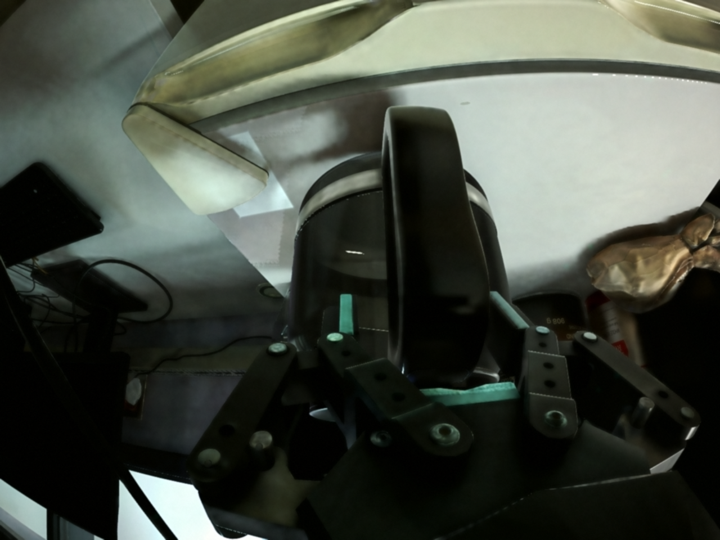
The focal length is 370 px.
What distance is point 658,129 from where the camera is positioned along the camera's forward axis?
0.639ft

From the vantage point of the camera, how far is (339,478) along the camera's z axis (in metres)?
0.068

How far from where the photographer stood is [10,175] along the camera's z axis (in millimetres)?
378

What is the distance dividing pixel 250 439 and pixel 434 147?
0.125 metres

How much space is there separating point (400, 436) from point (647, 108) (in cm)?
26.1

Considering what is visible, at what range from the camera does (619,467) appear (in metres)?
0.061

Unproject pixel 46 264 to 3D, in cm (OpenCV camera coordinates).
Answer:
(-70.5, -1.3, 62.4)

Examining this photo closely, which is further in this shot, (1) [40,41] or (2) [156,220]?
(2) [156,220]

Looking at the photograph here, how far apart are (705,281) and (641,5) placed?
0.308 m

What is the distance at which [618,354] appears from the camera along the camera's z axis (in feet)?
0.341

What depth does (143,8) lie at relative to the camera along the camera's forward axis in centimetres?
22.9

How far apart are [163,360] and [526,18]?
90.2 cm

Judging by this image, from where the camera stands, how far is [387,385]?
0.087 meters

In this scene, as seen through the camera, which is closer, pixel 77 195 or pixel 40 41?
pixel 40 41

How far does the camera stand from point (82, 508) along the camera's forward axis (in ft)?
1.377

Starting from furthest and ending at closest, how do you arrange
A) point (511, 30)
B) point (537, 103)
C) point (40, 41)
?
point (40, 41) > point (537, 103) > point (511, 30)

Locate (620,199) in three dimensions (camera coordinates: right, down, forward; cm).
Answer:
(23.3, -6.3, 27.0)
